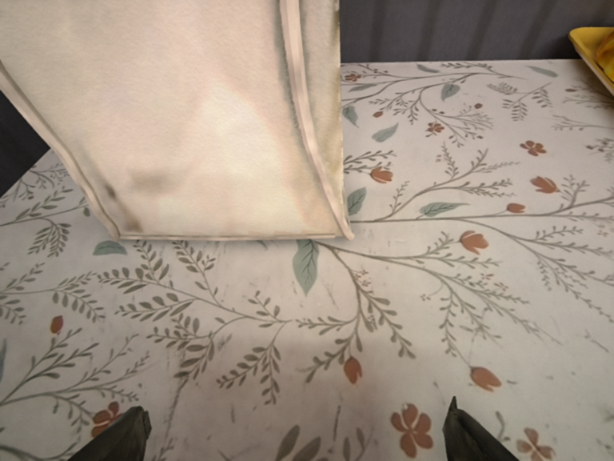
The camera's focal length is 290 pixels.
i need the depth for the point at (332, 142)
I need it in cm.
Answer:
12.4
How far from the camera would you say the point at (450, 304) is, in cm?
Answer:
14.8
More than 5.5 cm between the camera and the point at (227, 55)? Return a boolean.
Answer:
true
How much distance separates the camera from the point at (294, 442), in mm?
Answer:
117
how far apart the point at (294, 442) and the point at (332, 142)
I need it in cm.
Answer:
12.3
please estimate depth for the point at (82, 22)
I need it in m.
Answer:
0.100
